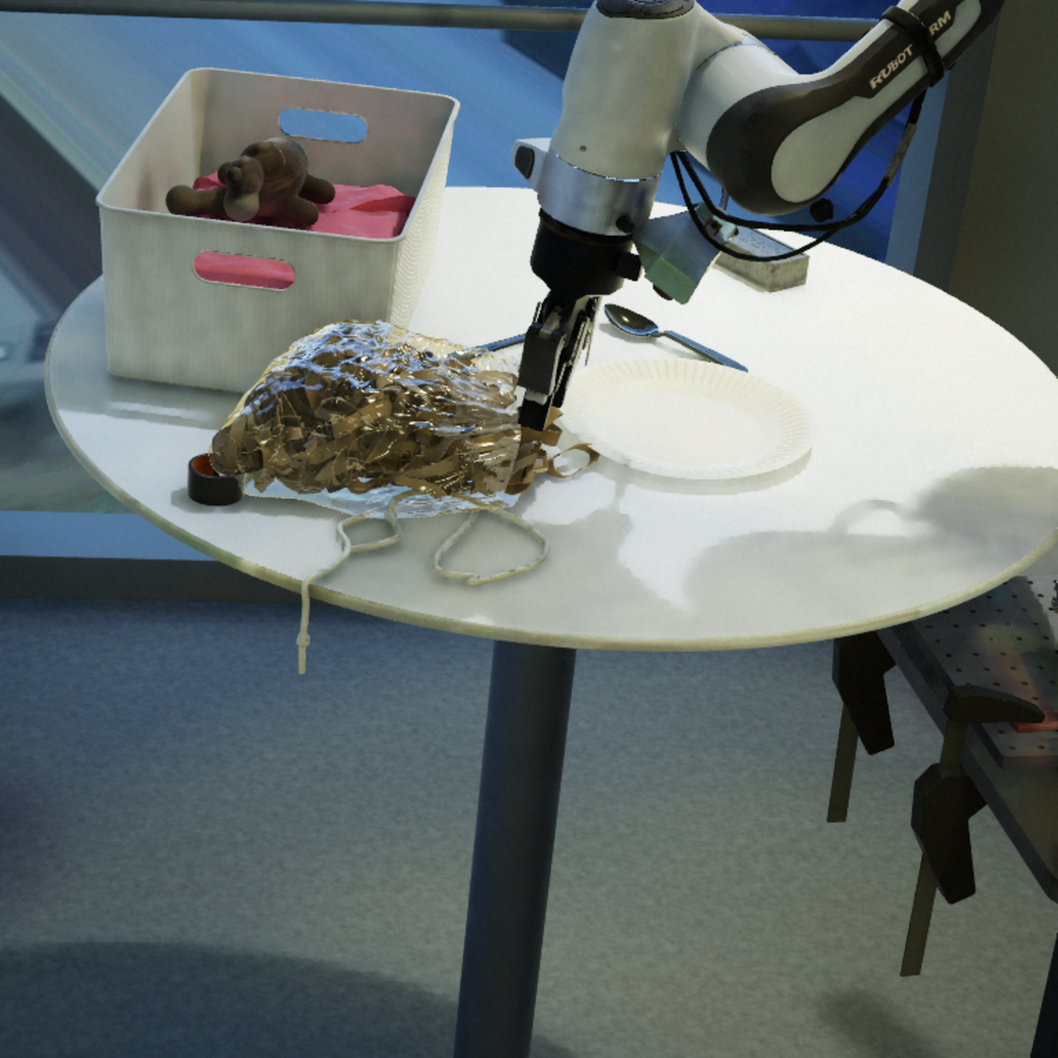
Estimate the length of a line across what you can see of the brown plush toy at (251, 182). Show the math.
Real span ≈ 7.3 cm
Edge pixels: (249, 220), (254, 142)
Span in pixels = √((254 - 249)² + (220 - 142)²) = 78 px
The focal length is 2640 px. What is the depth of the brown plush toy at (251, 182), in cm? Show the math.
Distance from the camera = focal length × real span / span in pixels = 2640 × 7.3 / 78 = 247.1 cm
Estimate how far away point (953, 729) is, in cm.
221.5
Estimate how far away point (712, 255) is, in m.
2.006
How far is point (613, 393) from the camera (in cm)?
230.6
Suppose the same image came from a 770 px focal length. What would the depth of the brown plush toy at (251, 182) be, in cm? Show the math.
Distance from the camera = focal length × real span / span in pixels = 770 × 7.3 / 78 = 72.1 cm
